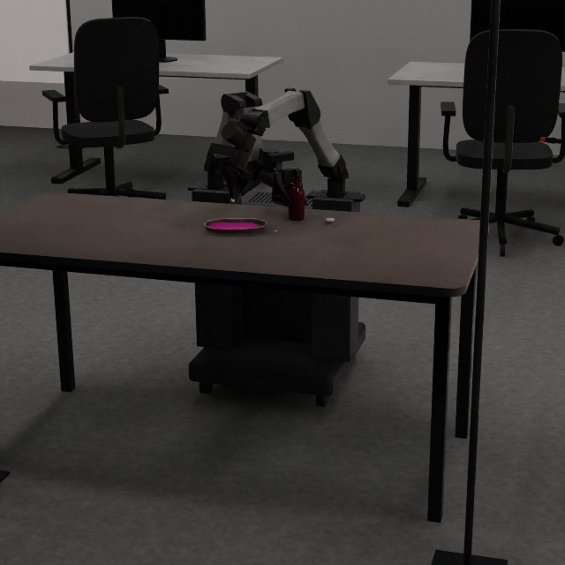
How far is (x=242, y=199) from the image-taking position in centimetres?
442.5

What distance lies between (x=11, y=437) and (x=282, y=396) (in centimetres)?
97.2

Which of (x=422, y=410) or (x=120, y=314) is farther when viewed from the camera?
(x=120, y=314)

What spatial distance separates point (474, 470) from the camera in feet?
10.07

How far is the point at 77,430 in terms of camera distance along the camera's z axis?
13.279 feet

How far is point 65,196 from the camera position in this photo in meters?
4.14

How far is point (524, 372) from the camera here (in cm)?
450.0

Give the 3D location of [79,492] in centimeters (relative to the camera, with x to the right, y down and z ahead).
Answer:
(-62.6, 64.8, 363.7)

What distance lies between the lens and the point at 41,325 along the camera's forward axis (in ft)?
16.44

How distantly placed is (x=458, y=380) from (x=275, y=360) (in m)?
0.71

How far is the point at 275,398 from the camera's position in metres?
4.29

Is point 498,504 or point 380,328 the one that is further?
point 380,328

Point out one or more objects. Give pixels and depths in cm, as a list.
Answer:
- dark red bottle (298,202): 378.9 cm
- kidney shaped tray (262,227): 369.2 cm

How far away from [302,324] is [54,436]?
3.298 feet

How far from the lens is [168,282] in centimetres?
553.1

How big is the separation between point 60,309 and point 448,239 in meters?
1.48

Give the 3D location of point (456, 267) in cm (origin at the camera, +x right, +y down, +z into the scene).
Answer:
(49.5, -4.1, 334.2)

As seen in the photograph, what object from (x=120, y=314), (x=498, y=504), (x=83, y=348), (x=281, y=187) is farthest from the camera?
(x=120, y=314)
